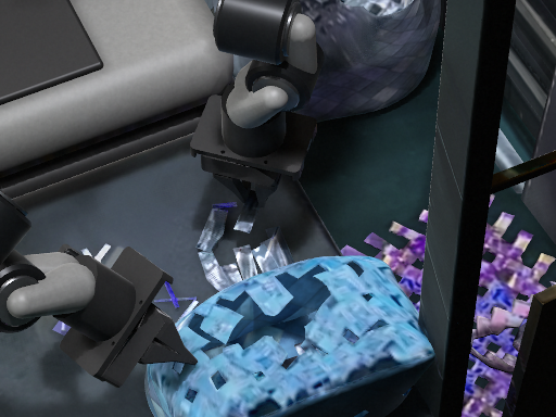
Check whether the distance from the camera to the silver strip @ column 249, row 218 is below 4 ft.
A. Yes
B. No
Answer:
B.
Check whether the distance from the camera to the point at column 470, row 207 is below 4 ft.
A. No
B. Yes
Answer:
A.
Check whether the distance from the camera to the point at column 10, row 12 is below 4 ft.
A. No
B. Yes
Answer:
A.
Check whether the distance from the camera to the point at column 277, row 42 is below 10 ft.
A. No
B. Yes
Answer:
B.
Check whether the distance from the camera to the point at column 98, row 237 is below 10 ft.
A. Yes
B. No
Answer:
A.
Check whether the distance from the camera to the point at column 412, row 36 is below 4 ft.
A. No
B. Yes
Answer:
A.
